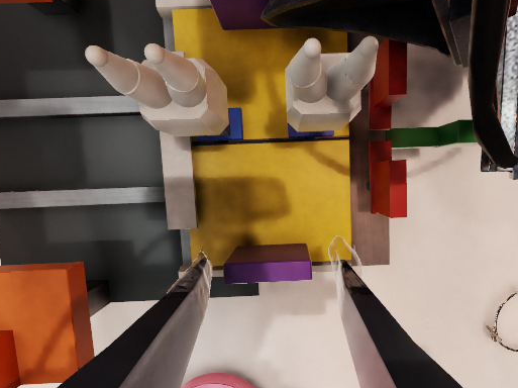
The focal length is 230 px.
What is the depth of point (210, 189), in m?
0.126
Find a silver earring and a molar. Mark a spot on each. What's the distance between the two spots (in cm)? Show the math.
Silver earring: pixel (495, 334), depth ≈ 18.6 cm
Molar: pixel (319, 83), depth ≈ 6.4 cm
Difference in the image plane ≈ 21.2 cm
Depth difference = 18.6 − 6.4 = 12.2 cm
Distance = √(difference in the image plane² + depth difference²) = √(21.2² + 12.2²) = 24.5 cm
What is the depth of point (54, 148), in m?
0.144
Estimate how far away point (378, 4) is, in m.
0.092
